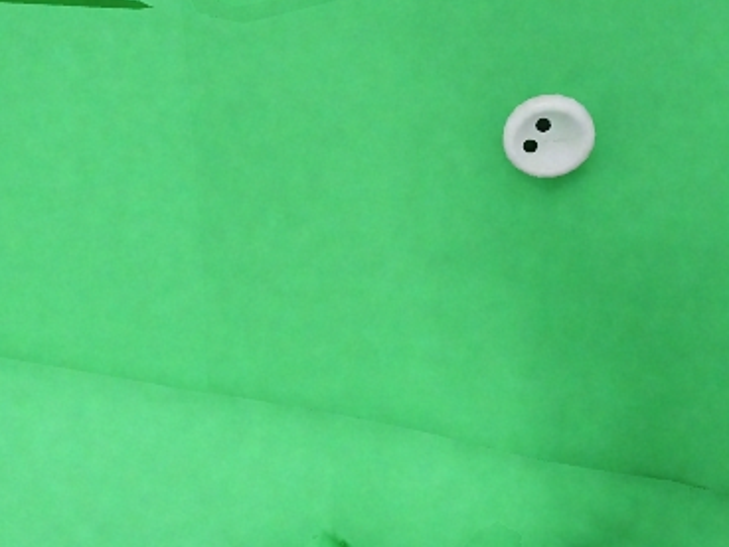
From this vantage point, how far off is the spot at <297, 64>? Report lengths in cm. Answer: 7.7
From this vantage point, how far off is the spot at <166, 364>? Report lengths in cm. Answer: 11.5
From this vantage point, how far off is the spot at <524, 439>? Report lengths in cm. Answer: 10.8
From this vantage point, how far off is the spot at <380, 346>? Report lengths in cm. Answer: 10.4
